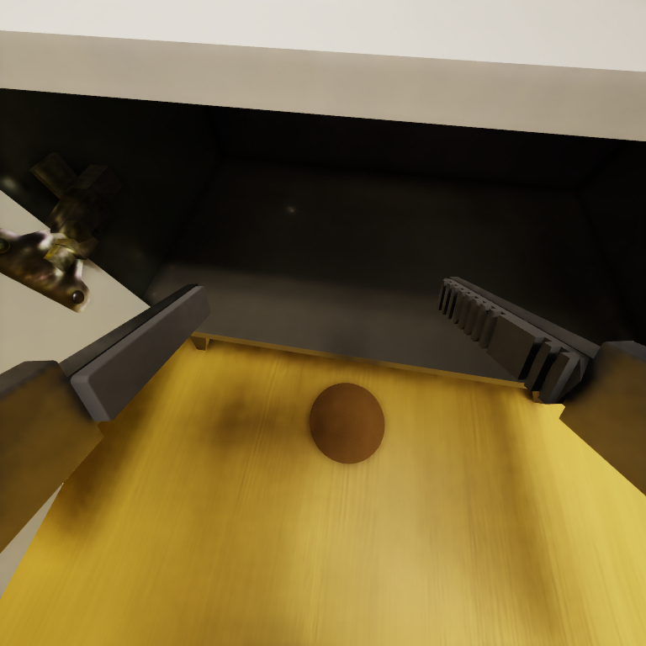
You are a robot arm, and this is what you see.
nearer to lens (pixel (203, 441) / pixel (150, 276)): pixel (150, 276)
range delta pixel (64, 162) minus pixel (150, 18) (cm): 8.6
farther one between pixel (313, 182) and pixel (644, 16): pixel (313, 182)
measured distance pixel (150, 18) to the brown coaster near (347, 420) (cm): 33.2
the brown coaster near (347, 420) distance from lens (cm): 31.0
estimated depth of pixel (500, 638) (cm): 22.8
direct distance pixel (203, 441)–pixel (64, 162) (cm): 29.5
